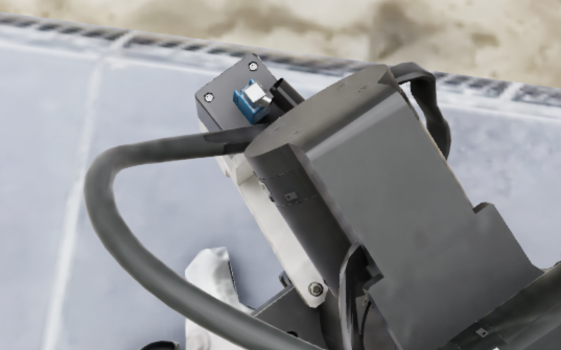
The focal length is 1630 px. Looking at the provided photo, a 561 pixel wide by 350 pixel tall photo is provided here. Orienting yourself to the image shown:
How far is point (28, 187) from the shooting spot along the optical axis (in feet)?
2.743

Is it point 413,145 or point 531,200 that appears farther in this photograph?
point 531,200

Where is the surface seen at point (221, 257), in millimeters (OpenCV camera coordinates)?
(-29, 41, 806)

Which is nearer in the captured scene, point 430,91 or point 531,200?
point 430,91

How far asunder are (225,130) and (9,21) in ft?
0.954

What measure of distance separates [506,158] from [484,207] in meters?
0.319

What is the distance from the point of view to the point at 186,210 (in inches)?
32.73

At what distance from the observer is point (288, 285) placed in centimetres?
63.8

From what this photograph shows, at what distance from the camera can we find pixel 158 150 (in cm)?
57.9

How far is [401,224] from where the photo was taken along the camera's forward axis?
51.3 centimetres

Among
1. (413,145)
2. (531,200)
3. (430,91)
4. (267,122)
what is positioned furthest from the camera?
(531,200)

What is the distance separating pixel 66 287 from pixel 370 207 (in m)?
0.345

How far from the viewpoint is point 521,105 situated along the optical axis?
840mm

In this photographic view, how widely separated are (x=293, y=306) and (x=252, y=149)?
106 millimetres

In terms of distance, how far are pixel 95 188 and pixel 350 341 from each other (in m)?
0.094

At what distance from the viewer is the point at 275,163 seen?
530 millimetres

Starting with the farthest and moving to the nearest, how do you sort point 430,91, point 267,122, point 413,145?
point 267,122, point 430,91, point 413,145

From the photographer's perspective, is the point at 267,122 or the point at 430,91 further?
the point at 267,122

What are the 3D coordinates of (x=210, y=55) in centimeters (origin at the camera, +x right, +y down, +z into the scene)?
(-3.6, -6.2, 85.0)

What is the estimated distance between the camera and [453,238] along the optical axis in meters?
0.517

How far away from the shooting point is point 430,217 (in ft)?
1.689

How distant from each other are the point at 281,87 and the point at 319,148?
4.11 inches

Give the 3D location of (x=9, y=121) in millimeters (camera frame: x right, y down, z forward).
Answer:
(-140, -28, 844)
